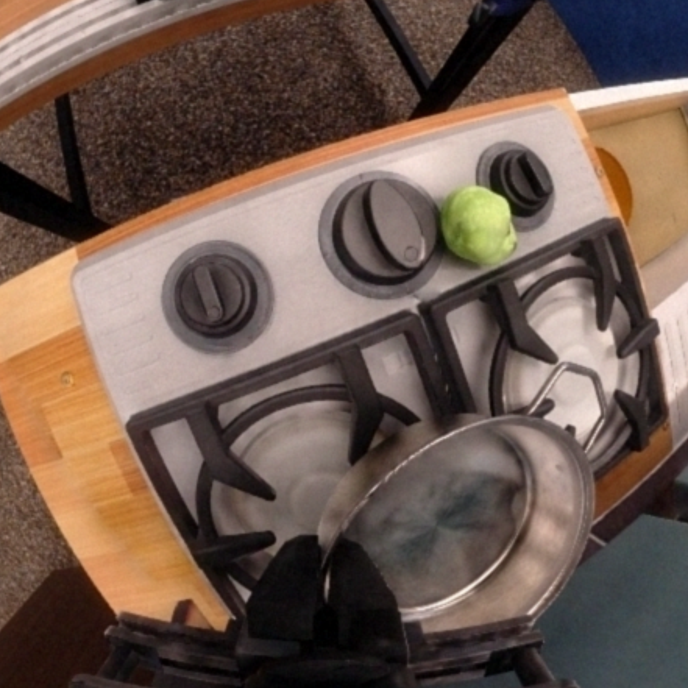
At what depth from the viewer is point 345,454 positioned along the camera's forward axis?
173 mm

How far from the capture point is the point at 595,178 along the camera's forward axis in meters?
0.192

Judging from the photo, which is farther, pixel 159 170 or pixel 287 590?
pixel 159 170

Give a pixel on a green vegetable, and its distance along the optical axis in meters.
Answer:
(482, 219), 0.148 meters

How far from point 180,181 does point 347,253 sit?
2.090 feet

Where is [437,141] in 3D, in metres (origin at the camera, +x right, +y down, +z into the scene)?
(0.047, -0.098, 0.176)

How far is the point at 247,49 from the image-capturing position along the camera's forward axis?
654 mm

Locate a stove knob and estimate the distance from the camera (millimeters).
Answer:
(397, 251), 154 millimeters

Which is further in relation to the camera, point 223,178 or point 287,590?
point 223,178

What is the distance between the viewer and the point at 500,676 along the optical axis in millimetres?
122

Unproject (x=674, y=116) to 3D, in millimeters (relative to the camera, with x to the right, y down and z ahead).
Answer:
(419, -260, 324)

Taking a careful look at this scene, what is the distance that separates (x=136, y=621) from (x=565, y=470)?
0.135 m

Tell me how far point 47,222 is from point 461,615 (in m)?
0.540

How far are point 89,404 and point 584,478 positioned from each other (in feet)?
0.699

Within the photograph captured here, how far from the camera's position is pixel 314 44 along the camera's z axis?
67.4cm

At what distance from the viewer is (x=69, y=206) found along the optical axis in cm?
42.3

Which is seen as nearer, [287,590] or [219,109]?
[287,590]

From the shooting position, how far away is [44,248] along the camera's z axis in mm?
625

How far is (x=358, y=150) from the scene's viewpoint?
0.599 ft
